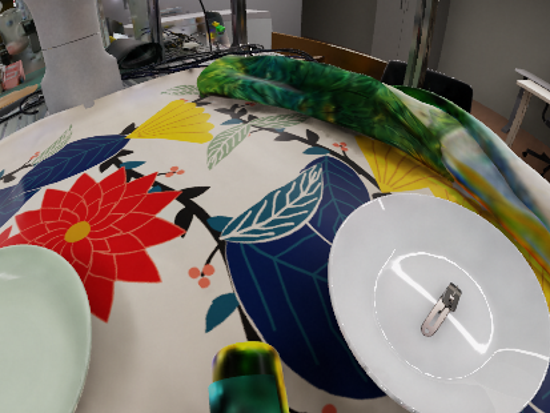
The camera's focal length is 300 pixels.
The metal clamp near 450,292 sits 20 centimeters from the camera.
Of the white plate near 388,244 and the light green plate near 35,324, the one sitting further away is the white plate.
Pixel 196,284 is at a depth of 22 centimeters.
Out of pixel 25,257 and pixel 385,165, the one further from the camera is pixel 385,165.
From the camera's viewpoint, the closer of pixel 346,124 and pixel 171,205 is pixel 171,205.
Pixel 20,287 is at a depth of 18 centimeters.
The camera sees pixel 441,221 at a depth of 26 centimeters.
